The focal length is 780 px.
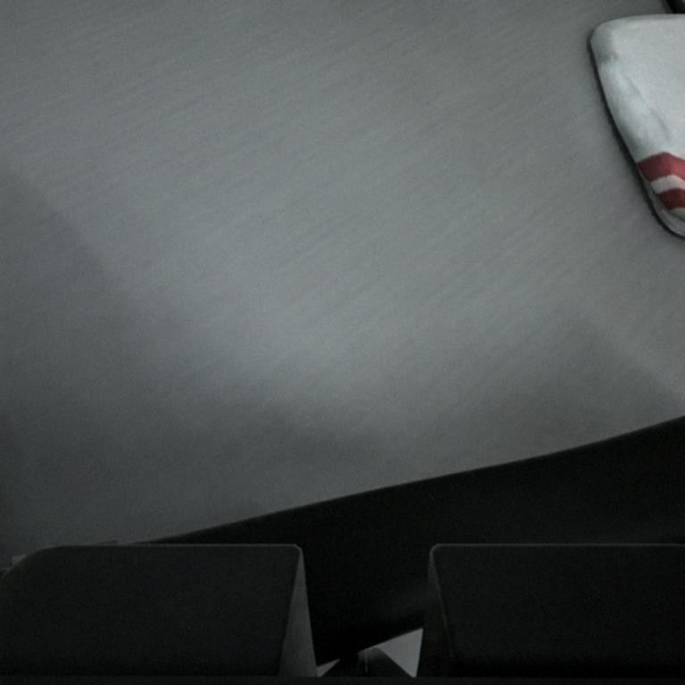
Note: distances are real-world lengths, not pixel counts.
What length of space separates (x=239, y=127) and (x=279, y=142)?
1.6 centimetres

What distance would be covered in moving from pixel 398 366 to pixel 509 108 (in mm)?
141

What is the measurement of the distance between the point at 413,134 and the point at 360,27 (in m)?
0.064

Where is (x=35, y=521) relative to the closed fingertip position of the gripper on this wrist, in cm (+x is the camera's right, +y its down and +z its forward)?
(-8.4, -1.8, 4.8)

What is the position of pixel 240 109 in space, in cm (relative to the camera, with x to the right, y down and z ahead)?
(-3.9, -8.8, 29.6)

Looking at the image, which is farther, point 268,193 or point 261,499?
point 268,193

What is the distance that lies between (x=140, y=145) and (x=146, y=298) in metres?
0.065

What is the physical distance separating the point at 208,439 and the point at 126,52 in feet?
0.539

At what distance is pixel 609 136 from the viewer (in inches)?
13.02

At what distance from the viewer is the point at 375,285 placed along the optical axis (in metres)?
0.265

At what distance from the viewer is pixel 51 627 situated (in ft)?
0.152

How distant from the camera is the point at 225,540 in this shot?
0.140m

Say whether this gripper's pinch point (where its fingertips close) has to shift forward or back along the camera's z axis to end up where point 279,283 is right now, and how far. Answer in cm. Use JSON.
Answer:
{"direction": "forward", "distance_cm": 10.2}

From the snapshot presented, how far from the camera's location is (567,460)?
0.485ft

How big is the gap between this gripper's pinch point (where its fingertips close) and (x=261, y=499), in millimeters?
71

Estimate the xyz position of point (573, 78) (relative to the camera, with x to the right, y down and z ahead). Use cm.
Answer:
(10.3, -11.7, 34.7)

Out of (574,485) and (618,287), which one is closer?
(574,485)

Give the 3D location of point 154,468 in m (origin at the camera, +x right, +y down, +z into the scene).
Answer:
(-0.052, 0.035, 0.217)

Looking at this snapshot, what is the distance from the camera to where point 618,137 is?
33.1cm

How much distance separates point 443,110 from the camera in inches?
12.54

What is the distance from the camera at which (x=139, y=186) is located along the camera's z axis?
0.877 feet

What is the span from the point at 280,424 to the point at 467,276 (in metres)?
0.090

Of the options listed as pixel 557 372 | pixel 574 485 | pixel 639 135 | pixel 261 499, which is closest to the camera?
pixel 574 485

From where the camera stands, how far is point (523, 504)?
0.142 m

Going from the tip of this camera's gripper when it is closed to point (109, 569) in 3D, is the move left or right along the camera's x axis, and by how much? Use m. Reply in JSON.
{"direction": "left", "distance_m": 0.020}

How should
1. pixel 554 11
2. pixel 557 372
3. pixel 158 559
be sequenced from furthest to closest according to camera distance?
pixel 554 11 > pixel 557 372 > pixel 158 559
